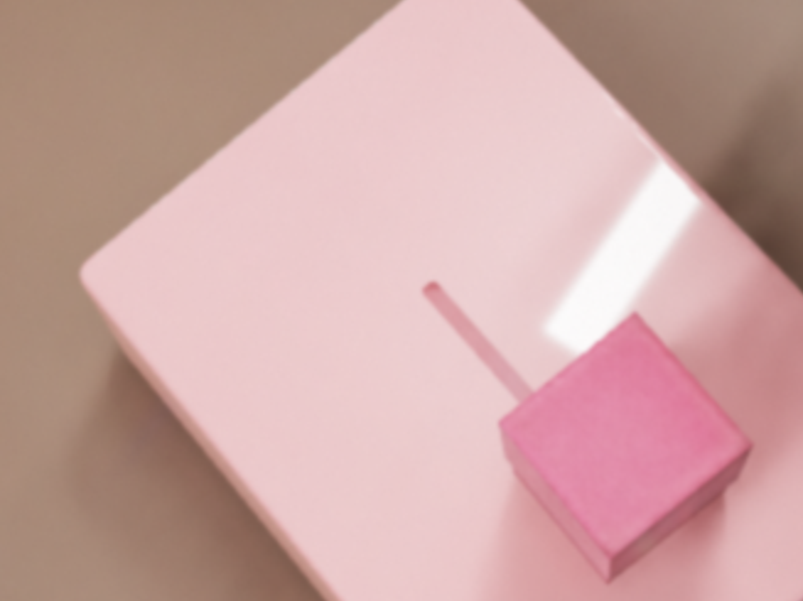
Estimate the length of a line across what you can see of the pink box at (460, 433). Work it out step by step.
Physical size ≈ 22.7 cm
Edge pixels: (299, 566), (726, 214)
Size in pixels = √((726 − 299)² + (566 − 214)²) = 553 px
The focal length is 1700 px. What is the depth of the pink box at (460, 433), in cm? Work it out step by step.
Depth = focal length × physical size ÷ size in pixels = 1700 × 22.7 ÷ 553 = 69.8 cm
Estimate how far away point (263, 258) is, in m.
0.730
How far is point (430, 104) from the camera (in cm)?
73.2
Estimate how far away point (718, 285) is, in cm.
69.4
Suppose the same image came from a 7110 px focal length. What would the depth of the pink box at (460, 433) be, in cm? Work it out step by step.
Depth = focal length × physical size ÷ size in pixels = 7110 × 22.7 ÷ 553 = 291.9 cm
